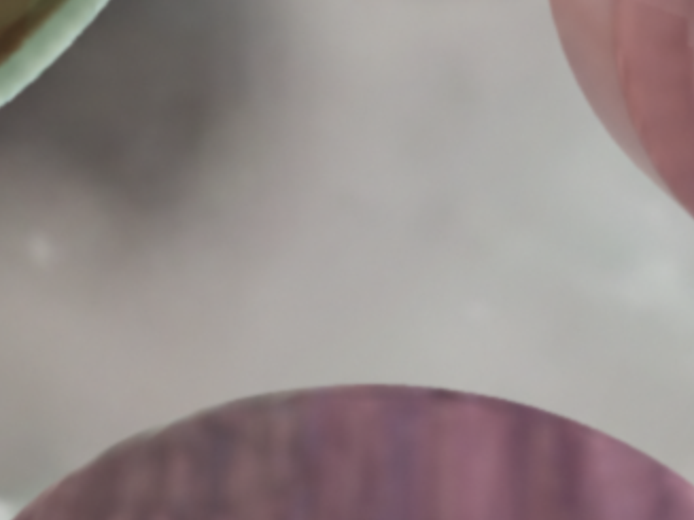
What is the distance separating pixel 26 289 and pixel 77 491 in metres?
0.248

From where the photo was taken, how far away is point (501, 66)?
331mm

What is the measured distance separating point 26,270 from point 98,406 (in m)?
0.035

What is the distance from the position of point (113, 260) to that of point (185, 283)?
16 millimetres

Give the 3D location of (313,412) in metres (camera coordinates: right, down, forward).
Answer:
(-0.002, 0.008, 0.083)

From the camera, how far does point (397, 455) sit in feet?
0.262

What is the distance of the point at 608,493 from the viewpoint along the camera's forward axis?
0.267ft

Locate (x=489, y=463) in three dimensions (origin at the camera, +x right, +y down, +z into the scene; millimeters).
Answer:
(7, 10, 80)

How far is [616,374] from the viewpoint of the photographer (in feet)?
1.210

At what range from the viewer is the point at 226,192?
0.329 m

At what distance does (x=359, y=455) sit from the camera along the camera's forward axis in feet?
0.263

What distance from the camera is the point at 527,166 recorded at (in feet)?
1.120

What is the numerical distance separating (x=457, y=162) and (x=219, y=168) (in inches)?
1.91

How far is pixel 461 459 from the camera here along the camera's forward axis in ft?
0.262

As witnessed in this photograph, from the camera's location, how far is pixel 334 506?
76mm

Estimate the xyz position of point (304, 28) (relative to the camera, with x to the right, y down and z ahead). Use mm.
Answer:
(-8, -44, 318)

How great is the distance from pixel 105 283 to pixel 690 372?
13.4cm
